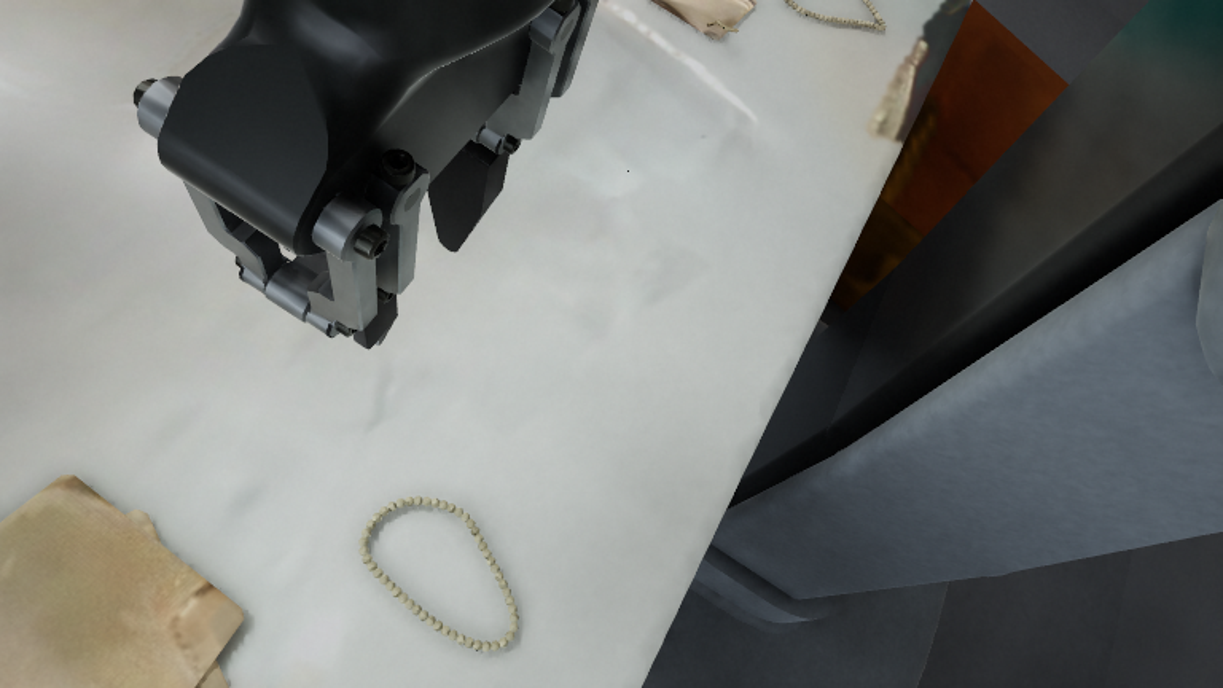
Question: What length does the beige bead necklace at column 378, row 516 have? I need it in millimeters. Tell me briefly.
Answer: It comes to about 74 millimetres.

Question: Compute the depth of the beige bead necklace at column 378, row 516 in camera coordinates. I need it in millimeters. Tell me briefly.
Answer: Looks like 264 millimetres.

